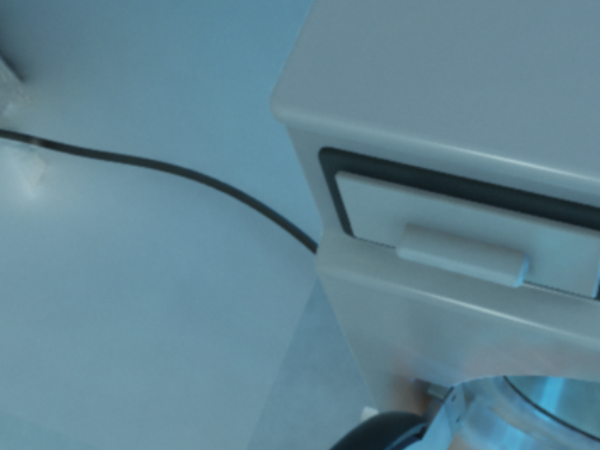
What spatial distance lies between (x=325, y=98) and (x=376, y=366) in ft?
0.727

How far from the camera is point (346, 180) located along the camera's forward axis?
1.129 ft

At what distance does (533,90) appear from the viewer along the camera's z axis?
1.021ft

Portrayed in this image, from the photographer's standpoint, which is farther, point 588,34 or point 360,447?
point 360,447

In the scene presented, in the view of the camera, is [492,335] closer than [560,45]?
No

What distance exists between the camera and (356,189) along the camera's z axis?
34.7 centimetres

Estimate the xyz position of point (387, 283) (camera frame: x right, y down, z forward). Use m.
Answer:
(0.039, 0.026, 0.399)

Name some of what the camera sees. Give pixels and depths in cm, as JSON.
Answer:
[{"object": "grey washing machine soap drawer", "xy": [432, 216], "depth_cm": 34.3}]

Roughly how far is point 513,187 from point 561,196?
0.65 inches

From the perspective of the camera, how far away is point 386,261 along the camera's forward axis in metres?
0.401

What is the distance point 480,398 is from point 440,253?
0.262 meters

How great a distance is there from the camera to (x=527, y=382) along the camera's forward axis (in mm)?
594

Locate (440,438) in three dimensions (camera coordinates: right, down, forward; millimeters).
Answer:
(84, 126, 531)

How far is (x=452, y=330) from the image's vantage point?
16.19 inches

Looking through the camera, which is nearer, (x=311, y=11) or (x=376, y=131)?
(x=376, y=131)

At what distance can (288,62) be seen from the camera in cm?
33.9

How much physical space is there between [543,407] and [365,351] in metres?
0.179

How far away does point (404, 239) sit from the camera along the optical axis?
35.2cm
